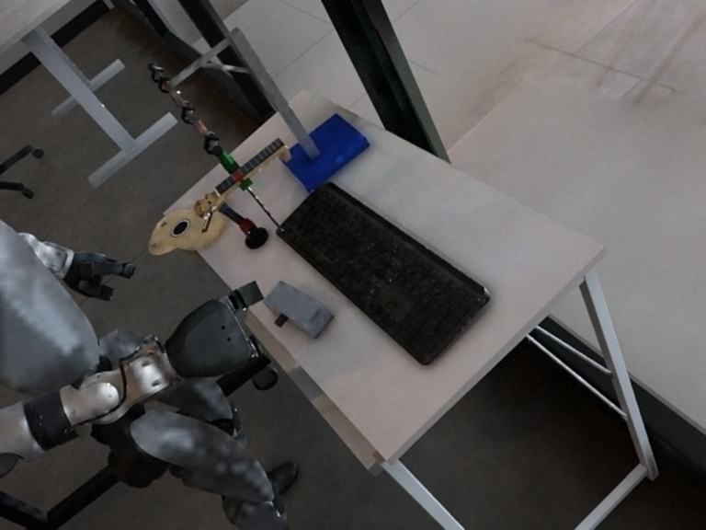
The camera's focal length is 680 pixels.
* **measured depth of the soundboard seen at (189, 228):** 51.6 inches
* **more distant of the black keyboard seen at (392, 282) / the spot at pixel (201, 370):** the black keyboard seen at (392, 282)
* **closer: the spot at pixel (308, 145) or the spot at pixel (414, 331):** the spot at pixel (414, 331)
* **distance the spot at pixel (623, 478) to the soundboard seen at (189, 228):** 40.0 inches
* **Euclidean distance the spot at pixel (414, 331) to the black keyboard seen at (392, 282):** 3.9 inches
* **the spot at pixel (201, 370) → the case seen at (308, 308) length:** 9.6 inches
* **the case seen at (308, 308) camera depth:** 39.0 inches
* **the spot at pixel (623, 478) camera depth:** 55.4 inches
